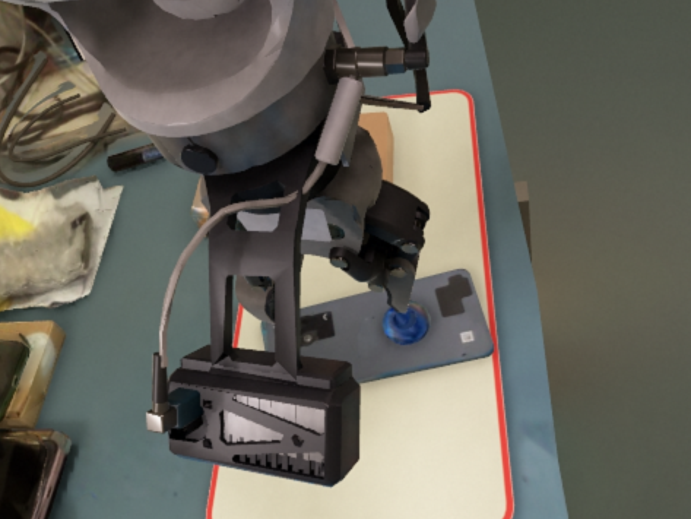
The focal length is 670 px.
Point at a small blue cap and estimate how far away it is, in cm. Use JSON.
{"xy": [402, 323], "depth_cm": 49.9}
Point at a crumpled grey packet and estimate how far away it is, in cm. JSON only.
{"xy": [2, 259], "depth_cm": 68.6}
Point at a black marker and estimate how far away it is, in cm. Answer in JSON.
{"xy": [138, 158], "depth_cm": 72.1}
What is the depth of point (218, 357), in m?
0.235
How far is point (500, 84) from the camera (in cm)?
171.8
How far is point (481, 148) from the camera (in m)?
0.598
